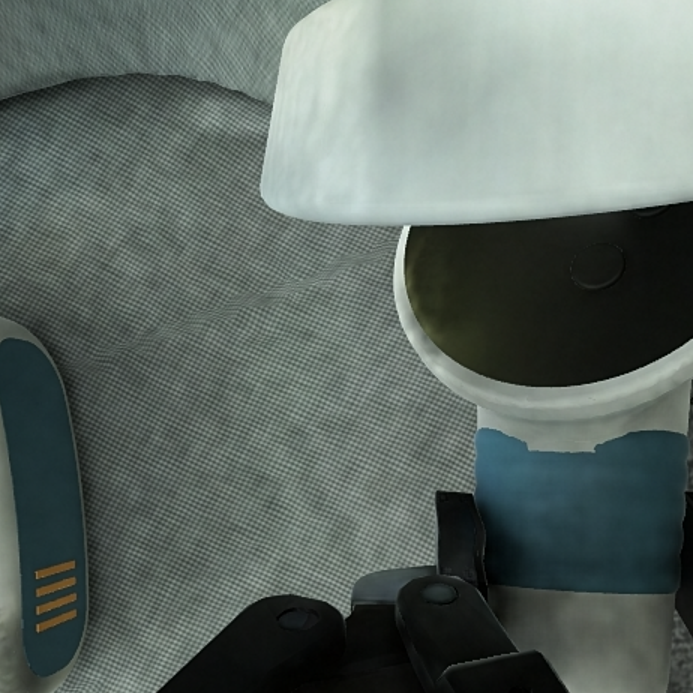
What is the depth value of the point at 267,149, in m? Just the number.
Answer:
0.127
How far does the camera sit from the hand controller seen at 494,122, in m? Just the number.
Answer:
0.093
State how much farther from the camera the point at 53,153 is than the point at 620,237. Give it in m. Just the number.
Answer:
0.326
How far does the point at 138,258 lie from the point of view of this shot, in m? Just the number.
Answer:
0.460
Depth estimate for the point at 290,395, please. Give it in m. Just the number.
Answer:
0.444
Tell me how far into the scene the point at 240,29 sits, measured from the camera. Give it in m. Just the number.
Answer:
0.440
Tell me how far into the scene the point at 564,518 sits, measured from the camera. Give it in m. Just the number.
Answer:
0.145
